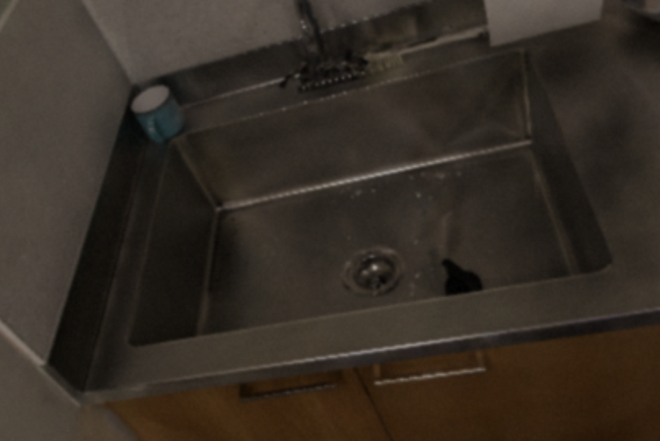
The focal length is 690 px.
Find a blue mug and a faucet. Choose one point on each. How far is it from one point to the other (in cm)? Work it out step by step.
Blue mug: pixel (161, 125), depth: about 156.1 cm
Faucet: pixel (305, 84), depth: about 151.0 cm
Gap across the image: about 33.3 cm
Depth gap = 156.1 - 151.0 = 5.1 cm
Straight-line distance = sqrt(gap across the image^2 + depth gap^2) = sqrt(33.3^2 + 5.1^2) = 33.7 cm
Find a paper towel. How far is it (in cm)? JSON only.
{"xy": [533, 4], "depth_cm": 120.6}
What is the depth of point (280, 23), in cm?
149.7
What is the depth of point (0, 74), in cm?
114.9
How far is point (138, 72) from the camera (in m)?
1.610
